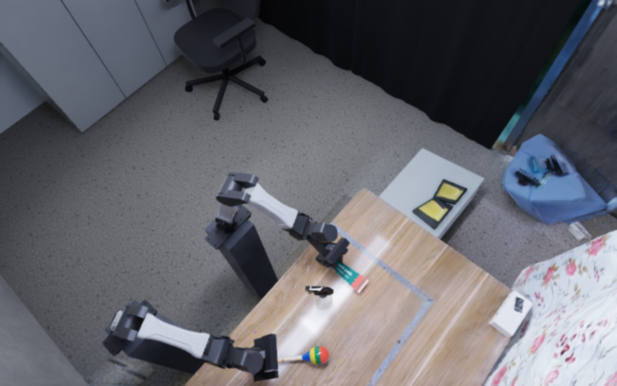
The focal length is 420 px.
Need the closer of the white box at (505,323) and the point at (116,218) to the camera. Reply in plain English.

The white box at (505,323), I think.

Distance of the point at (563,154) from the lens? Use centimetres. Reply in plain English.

It's 229 centimeters away.

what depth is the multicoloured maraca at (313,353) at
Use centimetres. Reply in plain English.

It's roughly 138 centimeters from the lens.

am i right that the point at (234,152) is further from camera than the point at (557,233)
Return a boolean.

true

